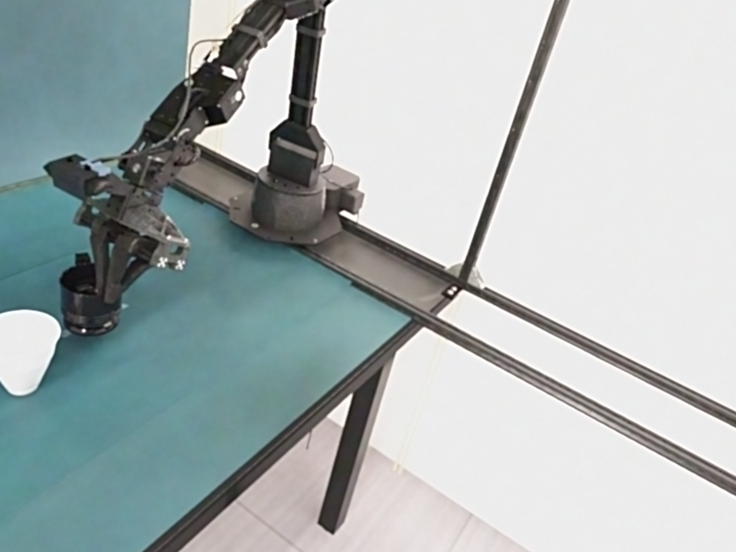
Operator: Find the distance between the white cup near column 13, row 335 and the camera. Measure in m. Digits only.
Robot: 0.714
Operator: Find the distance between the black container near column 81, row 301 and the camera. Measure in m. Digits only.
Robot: 0.740
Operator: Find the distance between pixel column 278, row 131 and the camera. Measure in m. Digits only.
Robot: 1.042
